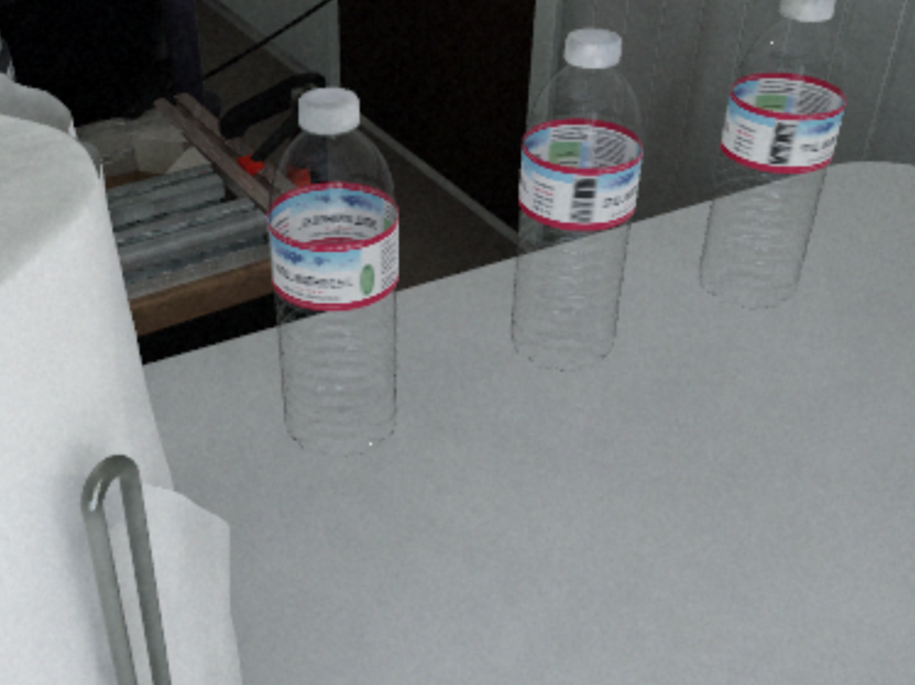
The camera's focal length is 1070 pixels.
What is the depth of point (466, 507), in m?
0.547
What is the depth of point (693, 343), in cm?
66.0
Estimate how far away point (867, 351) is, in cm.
65.0
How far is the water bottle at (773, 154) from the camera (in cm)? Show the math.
Physical size ≈ 17.5 cm
Edges: (736, 303), (806, 22)
Size in pixels = √((806 − 736)² + (303 − 22)²) = 290 px
Distance from the camera = focal length × physical size ÷ size in pixels = 1070 × 17.5 ÷ 290 = 64.6 cm
